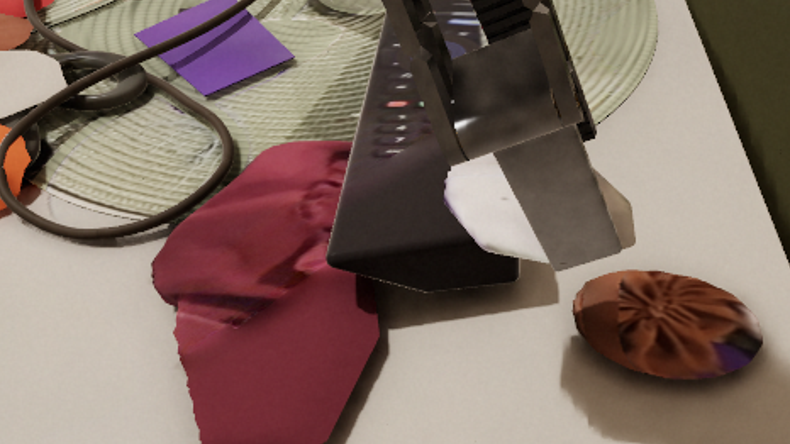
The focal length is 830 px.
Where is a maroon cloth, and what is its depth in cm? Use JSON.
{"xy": [251, 251], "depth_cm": 34.0}
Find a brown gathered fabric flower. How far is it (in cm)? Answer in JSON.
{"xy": [628, 314], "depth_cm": 31.8}
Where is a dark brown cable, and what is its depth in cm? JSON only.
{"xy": [122, 229], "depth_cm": 36.3}
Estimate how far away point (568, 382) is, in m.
0.31
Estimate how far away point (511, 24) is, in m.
0.25
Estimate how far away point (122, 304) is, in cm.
34.4
